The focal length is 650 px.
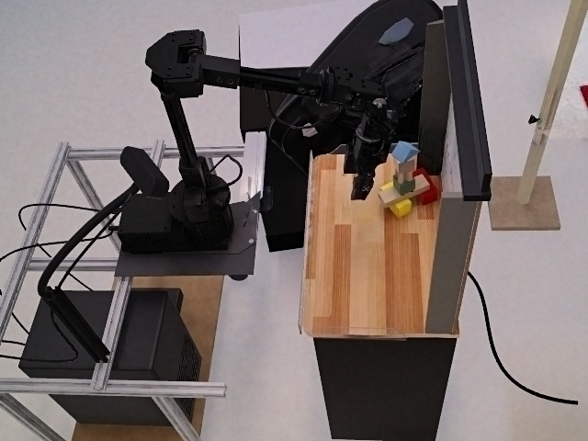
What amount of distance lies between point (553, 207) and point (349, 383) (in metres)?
0.899

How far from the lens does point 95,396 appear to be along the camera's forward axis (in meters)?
1.254

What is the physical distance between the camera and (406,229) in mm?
1168

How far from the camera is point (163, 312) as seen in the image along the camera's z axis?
119.9cm

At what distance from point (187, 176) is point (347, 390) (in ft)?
1.724

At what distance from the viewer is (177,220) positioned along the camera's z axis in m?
1.128

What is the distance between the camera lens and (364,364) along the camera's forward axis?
1149 millimetres

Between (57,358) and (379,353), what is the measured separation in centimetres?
57.1

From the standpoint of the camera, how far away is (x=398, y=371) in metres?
1.165

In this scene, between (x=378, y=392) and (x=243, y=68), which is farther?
(x=378, y=392)

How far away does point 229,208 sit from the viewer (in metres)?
1.158

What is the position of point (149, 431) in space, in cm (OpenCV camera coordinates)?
(-30.6, 44.5, 137.6)

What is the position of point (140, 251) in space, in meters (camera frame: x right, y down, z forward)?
(-0.274, 0.055, 1.160)

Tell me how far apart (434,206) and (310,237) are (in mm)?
233

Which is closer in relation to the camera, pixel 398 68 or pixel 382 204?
pixel 382 204

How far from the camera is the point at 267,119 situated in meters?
1.444

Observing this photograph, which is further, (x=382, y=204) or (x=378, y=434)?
(x=378, y=434)
